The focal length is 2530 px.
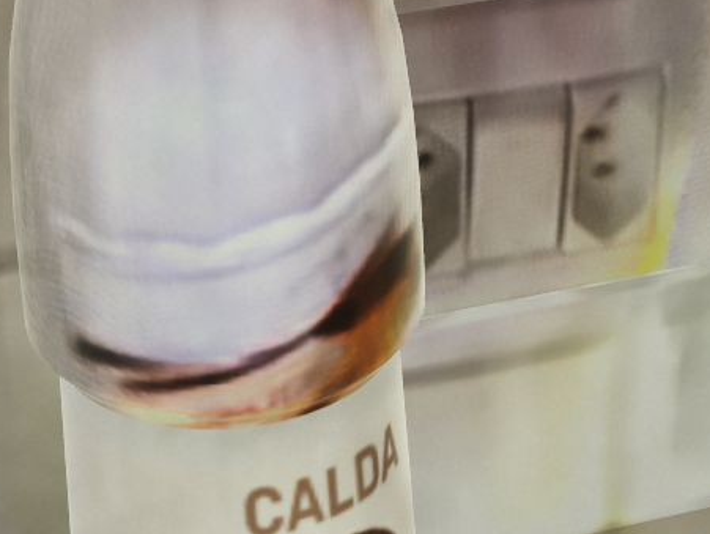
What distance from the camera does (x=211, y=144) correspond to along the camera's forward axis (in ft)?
1.45

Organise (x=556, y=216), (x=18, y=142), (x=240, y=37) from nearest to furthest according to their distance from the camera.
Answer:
(x=240, y=37) → (x=18, y=142) → (x=556, y=216)

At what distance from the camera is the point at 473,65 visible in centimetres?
54.6

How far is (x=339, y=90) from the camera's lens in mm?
449

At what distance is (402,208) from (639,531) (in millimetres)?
195

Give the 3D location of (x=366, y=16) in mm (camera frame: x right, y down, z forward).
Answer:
(2, -45, 452)

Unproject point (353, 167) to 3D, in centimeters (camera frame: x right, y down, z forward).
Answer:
(0.0, -1.8, 45.6)

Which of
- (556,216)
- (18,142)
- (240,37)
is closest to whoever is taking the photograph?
(240,37)

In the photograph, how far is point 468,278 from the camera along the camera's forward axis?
0.57 metres

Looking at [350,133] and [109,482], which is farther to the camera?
[109,482]

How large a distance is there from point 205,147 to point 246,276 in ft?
0.09

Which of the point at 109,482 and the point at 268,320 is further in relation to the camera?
the point at 109,482

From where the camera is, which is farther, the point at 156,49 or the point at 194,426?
the point at 194,426

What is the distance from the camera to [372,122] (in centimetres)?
45.7

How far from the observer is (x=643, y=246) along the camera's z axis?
23.10 inches

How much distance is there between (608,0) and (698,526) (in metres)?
0.16

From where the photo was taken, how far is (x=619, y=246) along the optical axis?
584mm

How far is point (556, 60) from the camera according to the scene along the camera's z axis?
1.813ft

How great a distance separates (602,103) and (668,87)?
0.053 feet

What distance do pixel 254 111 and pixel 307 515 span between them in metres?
0.09

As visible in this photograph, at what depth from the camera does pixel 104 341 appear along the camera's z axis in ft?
1.53

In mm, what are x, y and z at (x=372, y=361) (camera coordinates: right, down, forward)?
(3, 18, 477)

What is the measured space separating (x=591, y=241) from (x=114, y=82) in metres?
0.17
